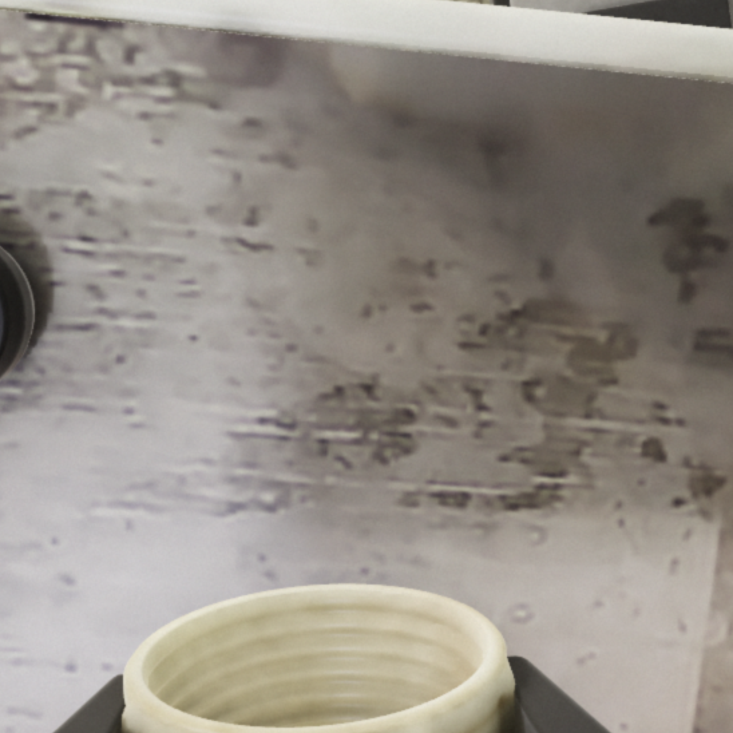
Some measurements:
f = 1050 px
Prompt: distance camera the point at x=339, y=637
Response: approx. 0.124 m

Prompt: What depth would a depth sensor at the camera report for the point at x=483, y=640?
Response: approx. 0.107 m

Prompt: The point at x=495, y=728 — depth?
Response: approx. 0.098 m

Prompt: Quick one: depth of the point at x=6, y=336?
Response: approx. 0.160 m

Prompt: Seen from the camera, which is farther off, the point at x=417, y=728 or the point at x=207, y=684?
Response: the point at x=207, y=684

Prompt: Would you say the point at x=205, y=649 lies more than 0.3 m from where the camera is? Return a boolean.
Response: false

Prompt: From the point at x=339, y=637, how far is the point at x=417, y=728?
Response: approx. 0.035 m

